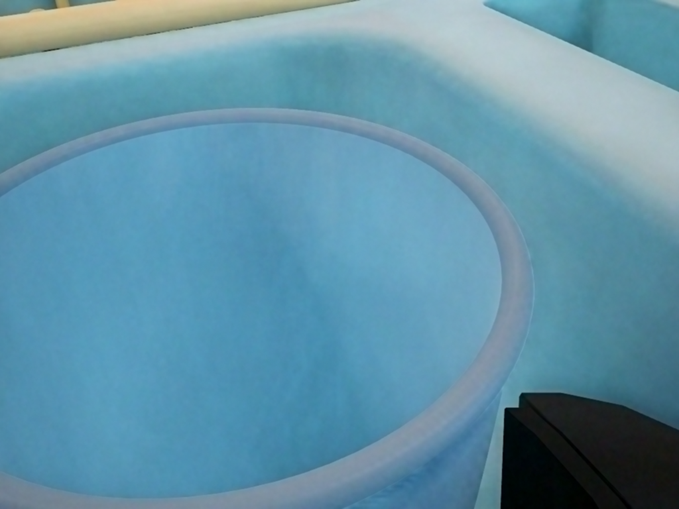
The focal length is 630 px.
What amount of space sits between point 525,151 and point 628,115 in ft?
0.050

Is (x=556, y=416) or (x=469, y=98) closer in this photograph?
(x=556, y=416)

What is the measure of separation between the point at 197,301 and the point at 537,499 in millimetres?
47

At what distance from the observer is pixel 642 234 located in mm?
76

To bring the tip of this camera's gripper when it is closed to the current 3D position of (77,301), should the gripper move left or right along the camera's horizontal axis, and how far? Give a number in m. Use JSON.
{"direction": "left", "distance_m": 0.023}

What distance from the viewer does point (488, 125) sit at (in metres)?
0.102

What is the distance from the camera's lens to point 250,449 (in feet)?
0.317

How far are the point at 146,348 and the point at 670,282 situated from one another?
0.209ft

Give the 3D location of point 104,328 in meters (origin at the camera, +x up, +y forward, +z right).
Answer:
(-0.009, 0.074, -0.028)

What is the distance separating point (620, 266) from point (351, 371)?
3.8cm

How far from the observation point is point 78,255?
0.227 ft

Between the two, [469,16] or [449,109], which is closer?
[449,109]

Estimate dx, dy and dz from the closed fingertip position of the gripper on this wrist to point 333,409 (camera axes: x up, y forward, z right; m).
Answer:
(0.004, 0.013, 0.005)

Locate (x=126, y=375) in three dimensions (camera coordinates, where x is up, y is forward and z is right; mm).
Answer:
(-15, 79, -27)

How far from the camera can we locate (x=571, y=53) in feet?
0.370

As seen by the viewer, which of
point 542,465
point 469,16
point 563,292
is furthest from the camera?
point 469,16

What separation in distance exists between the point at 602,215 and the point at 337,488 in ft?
0.204

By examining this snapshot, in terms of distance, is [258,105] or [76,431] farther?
[258,105]

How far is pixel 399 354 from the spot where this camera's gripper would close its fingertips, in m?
0.020

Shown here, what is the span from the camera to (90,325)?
2.85 inches

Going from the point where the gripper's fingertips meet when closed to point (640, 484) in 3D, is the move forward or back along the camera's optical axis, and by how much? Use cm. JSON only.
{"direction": "back", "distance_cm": 2.8}

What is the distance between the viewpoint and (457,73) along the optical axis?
0.362ft

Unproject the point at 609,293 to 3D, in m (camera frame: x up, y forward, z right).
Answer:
(-0.005, 0.083, 0.035)

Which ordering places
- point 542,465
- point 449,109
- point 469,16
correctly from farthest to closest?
point 469,16 → point 449,109 → point 542,465

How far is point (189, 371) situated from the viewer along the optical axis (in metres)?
0.086

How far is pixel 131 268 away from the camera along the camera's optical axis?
0.075 m
